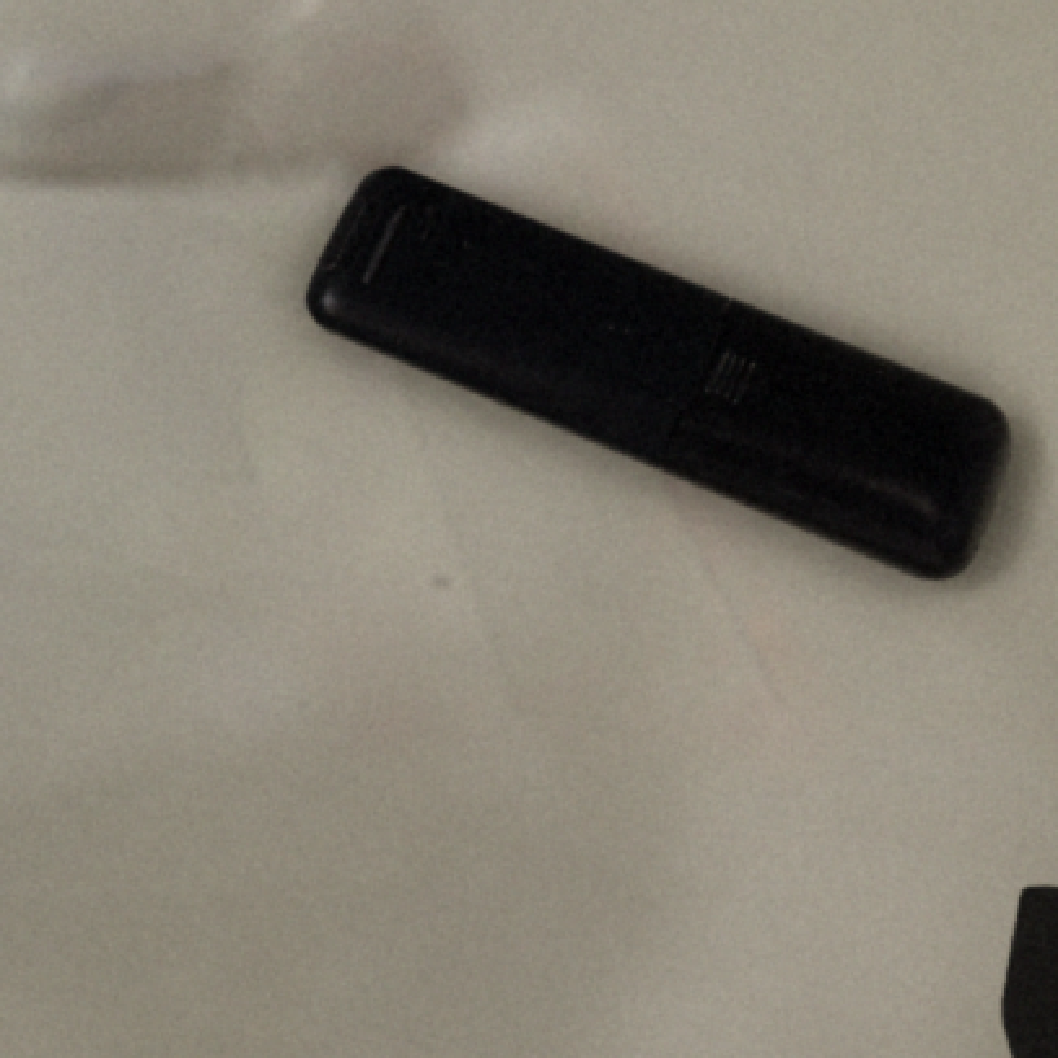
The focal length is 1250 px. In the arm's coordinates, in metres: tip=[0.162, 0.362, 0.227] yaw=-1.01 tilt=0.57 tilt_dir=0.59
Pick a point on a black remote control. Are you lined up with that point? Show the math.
Black remote control: at (602, 351)
Going straight down, the gripper lands at: (514, 832)
Offset right in the image: about 0.017 m
Offset up in the image: about 0.090 m
Image right, in the arm's axes = (cos(yaw), sin(yaw)) = (cos(-1.01), sin(-1.01)) = (0.532, -0.847)
Image up, in the arm's axes = (-sin(yaw), cos(yaw)) = (0.847, 0.532)
Move = offset right * image right + offset up * image up = 0.017 * (0.532, -0.847) + 0.090 * (0.847, 0.532) = (0.085, 0.033) m
Target = tip + move = (0.162, 0.362) + (0.085, 0.033) = (0.247, 0.395) m
Distance to move = sqrt(0.085^2 + 0.033^2) = 0.091 m
Lined up (within 0.02 m)? 0.091 >= 0.02, so no
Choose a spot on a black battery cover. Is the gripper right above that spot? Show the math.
Black battery cover: at (737, 429)
Going straight down, the gripper lands at: (514, 832)
Offset right in the image: about 0.043 m
Offset up in the image: about 0.074 m
Image right, in the arm's axes = (cos(yaw), sin(yaw)) = (cos(-1.01), sin(-1.01)) = (0.532, -0.847)
Image up, in the arm's axes = (-sin(yaw), cos(yaw)) = (0.847, 0.532)
Move = offset right * image right + offset up * image up = 0.043 * (0.532, -0.847) + 0.074 * (0.847, 0.532) = (0.086, 0.003) m
Target = tip + move = (0.162, 0.362) + (0.086, 0.003) = (0.248, 0.365) m
Distance to move = sqrt(0.086^2 + 0.003^2) = 0.086 m
Lined up (within 0.02 m)? 0.086 >= 0.02, so no
